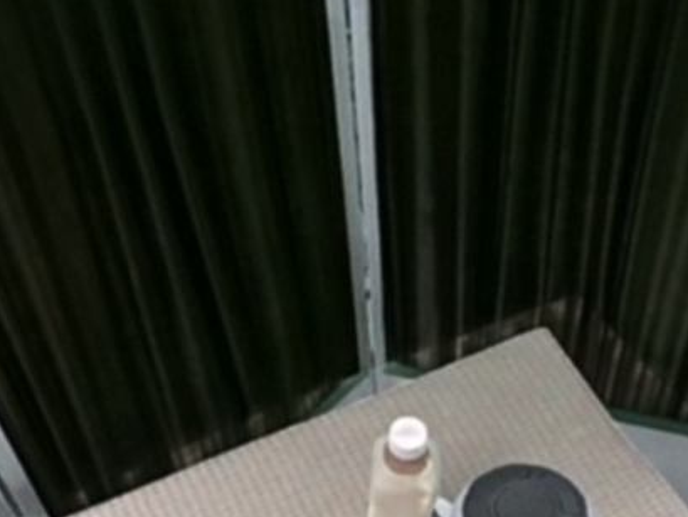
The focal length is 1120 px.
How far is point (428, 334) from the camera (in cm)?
188.7
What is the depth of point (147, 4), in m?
1.167
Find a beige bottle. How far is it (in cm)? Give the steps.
Position in the image: (399, 506)
Opposite edges: (370, 505), (432, 509)
Size in pixels = √((432 − 370)² + (509 − 505)²) = 62 px
Actual size ≈ 5.2 cm
Distance from the camera = focal length × actual size / size in pixels = 1120 × 5.2 / 62 = 93.9 cm
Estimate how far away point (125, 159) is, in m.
1.256
